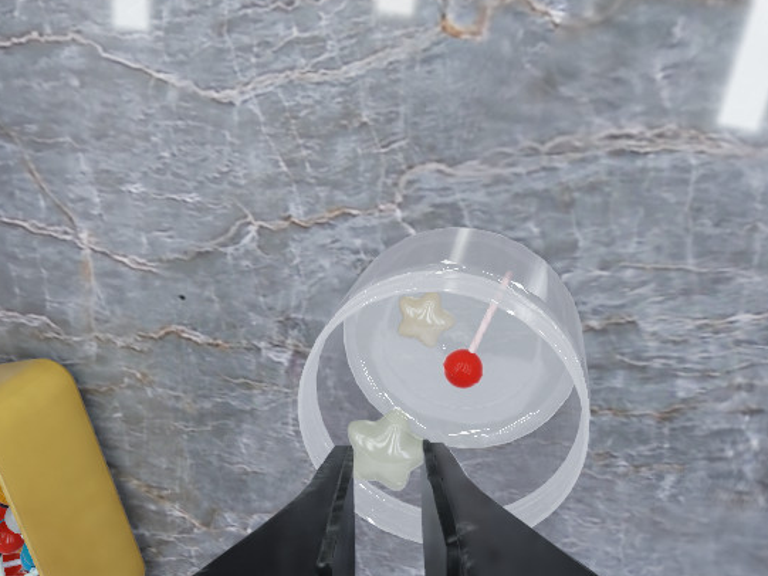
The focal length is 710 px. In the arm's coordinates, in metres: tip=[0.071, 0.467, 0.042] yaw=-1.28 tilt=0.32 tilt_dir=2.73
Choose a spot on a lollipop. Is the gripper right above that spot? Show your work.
Lollipop: pixel (457, 366)
Where the gripper would land: (438, 354)
Error right in the picture ≈ 0.008 m
Error up in the picture ≈ 0.001 m
Picture right, in the arm's axes = (cos(yaw), sin(yaw)) = (cos(-1.28), sin(-1.28)) = (0.287, -0.958)
Picture up, in the arm's axes = (-sin(yaw), cos(yaw)) = (0.958, 0.287)
Move = error right × picture right + error up × picture up = 0.008 × (0.287, -0.958) + 0.001 × (0.958, 0.287) = (0.003, -0.007) m
Goal = tip + move = (0.071, 0.467) + (0.003, -0.007) = (0.074, 0.460) m
Length of the move = √(0.003² + (-0.007)²) = 0.008 m
Lined up (within 0.02 m)? 0.008 < 0.02, so yes
